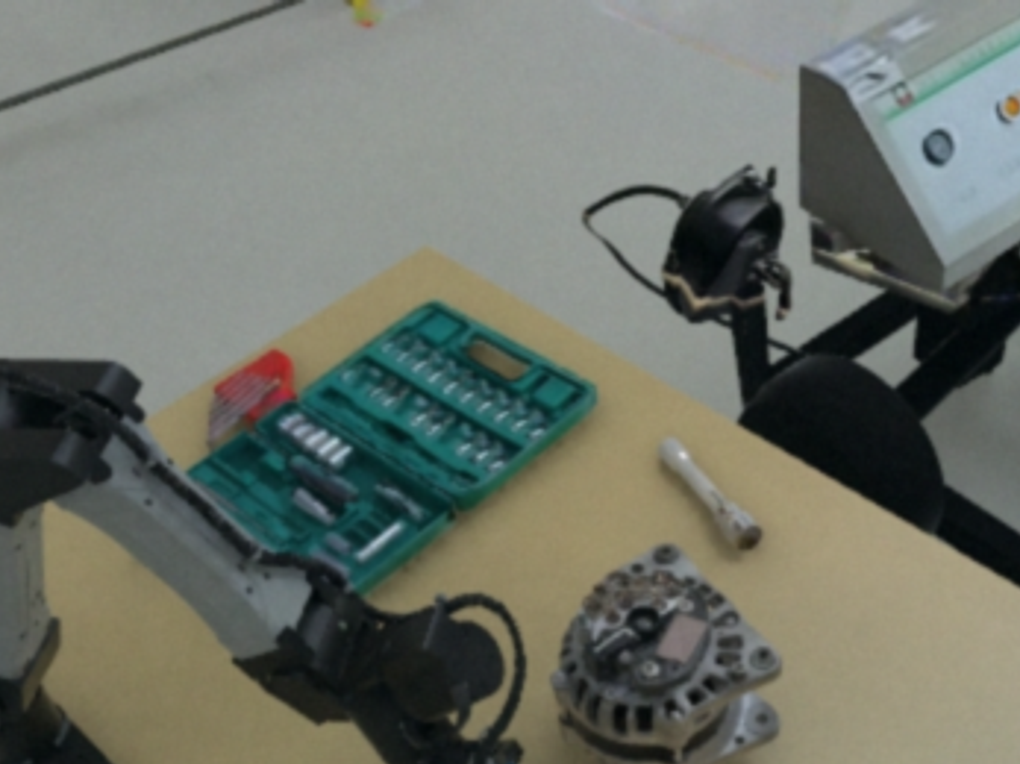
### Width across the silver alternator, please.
159 mm

